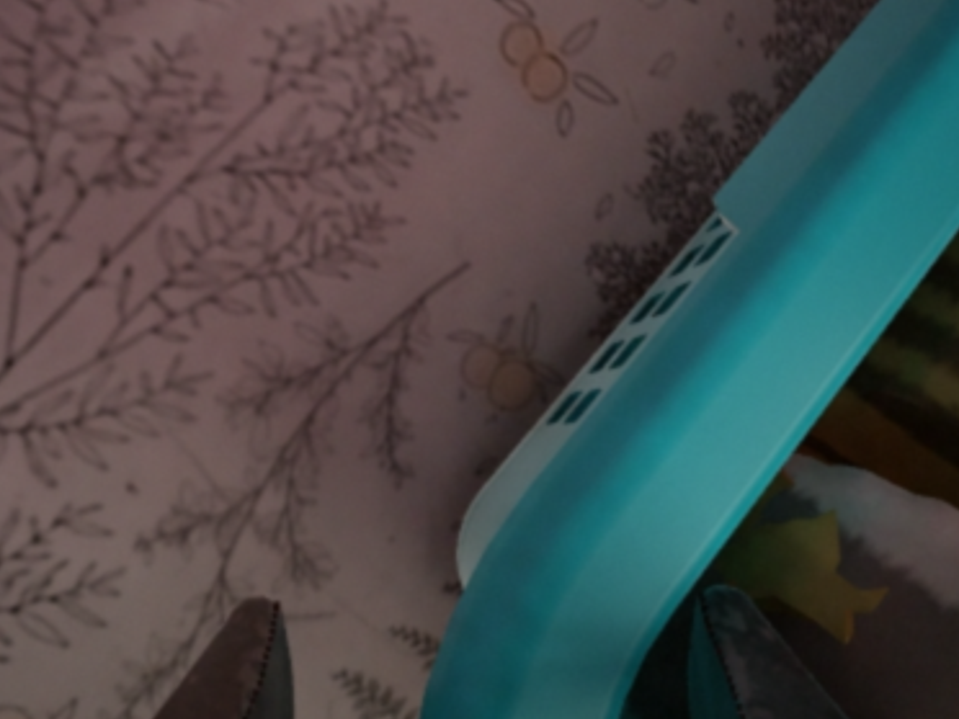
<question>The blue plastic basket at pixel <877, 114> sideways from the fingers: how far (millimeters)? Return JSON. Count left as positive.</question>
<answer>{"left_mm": -36}</answer>
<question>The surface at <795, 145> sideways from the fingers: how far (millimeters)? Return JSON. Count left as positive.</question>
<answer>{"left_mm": -31}</answer>
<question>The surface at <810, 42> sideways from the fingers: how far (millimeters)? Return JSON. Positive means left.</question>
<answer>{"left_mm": -73}</answer>
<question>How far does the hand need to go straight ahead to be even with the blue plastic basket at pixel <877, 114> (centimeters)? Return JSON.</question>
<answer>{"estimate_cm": 2.4}</answer>
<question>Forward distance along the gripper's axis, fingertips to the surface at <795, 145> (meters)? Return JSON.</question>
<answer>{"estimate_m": 0.028}</answer>
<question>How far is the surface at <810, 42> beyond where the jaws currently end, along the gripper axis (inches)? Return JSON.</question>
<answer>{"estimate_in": 5.9}</answer>
